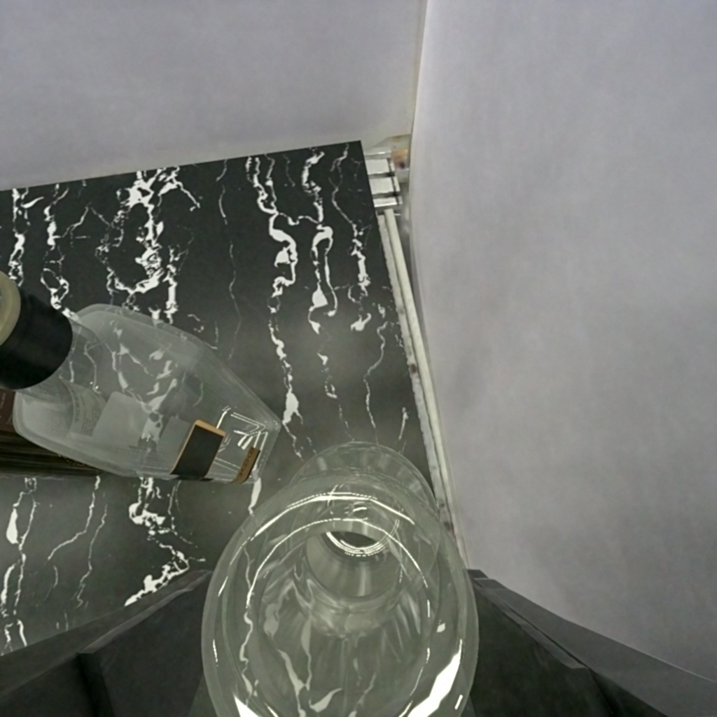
> you need to point at the surface at (620, 321) - up or down in your camera picture? Tell me briefly.
Move the hand up.
> you need to point at the surface at (276, 201) - up or down in your camera picture? Tell me briefly.
Move the hand up.
> Right or left: which way to slide the gripper toward the clear liquor bottle near (180, 428)? Tell me briefly.
Left, as far as I can tell.
> Align with the surface at (211, 512): left or right? Tell me briefly.
Hmm, left.
> if the hand moves 4cm straight ahead, does it still fall short of the clear liquor bottle near (180, 428)
Return a boolean.
True
